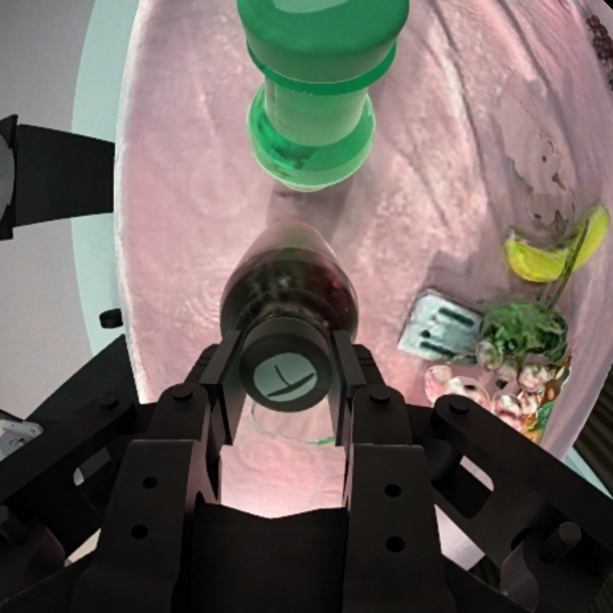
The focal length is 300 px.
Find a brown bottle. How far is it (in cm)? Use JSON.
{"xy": [261, 290], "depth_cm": 10.8}
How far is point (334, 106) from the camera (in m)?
0.06
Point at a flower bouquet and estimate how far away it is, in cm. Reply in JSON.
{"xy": [510, 339], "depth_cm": 25.1}
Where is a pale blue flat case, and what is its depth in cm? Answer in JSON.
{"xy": [430, 335], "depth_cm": 28.4}
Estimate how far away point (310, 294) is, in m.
0.11
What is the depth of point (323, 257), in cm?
12.4
